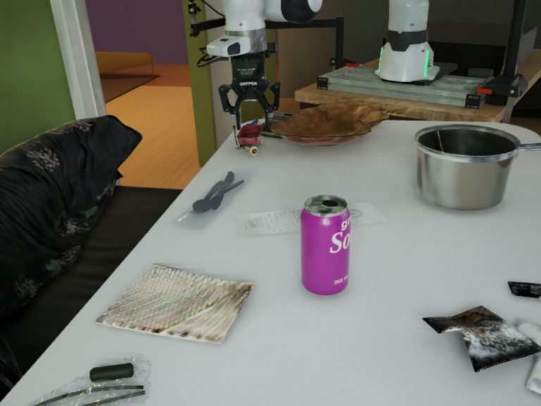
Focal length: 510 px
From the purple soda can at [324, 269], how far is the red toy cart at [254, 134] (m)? 0.641 metres.
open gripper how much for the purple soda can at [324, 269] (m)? 0.064 metres.
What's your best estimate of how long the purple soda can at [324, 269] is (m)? 0.131 metres.
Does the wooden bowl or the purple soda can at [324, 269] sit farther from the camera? The wooden bowl.
